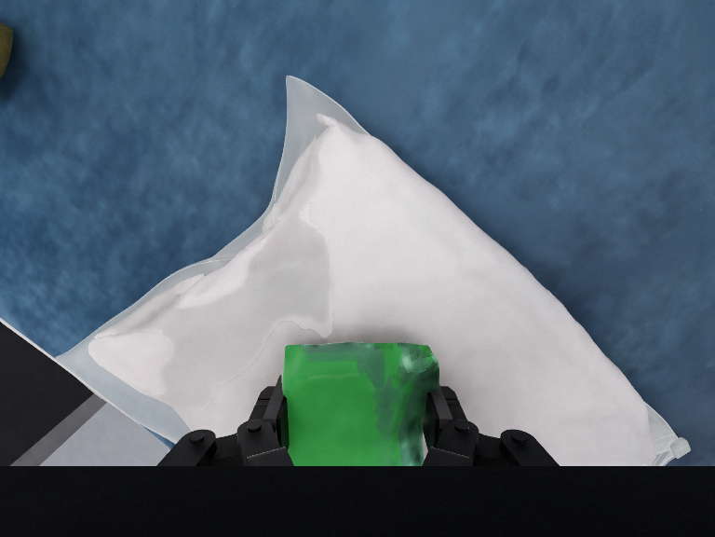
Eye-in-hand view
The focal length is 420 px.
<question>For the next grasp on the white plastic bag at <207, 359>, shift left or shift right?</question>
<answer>left</answer>
